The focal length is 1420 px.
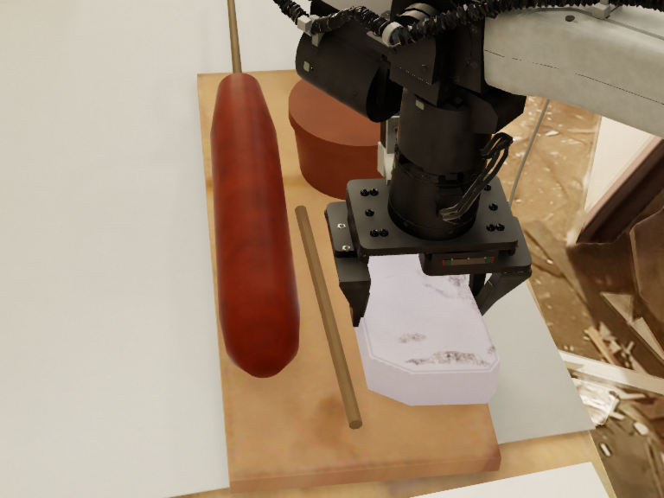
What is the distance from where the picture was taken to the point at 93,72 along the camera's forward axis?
48.51 inches

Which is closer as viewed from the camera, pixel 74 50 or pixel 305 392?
pixel 305 392

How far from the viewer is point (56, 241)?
1.063 meters

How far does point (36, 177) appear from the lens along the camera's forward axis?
3.677 ft

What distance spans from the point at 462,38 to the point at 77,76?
1.801 ft

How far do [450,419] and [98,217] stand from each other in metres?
0.334

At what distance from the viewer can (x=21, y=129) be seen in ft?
3.835

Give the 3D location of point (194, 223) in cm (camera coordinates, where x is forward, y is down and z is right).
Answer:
(108.1, -1.9, -10.5)

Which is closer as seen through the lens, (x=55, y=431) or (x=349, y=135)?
(x=55, y=431)

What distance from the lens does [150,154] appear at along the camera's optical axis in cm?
114.5

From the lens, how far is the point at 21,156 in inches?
44.92

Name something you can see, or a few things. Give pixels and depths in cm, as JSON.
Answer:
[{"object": "long brown rod", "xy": [330, 332], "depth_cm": 96.6}, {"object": "red handled screwdriver", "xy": [255, 271], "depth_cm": 94.3}]

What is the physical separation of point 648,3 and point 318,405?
1.160ft

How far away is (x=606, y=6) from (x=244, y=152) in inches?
15.20

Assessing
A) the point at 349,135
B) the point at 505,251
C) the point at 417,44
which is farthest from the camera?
the point at 349,135

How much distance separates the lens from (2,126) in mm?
1171

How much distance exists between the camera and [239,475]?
0.881 m

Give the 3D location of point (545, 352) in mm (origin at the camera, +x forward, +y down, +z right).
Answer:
(986, 72, 149)
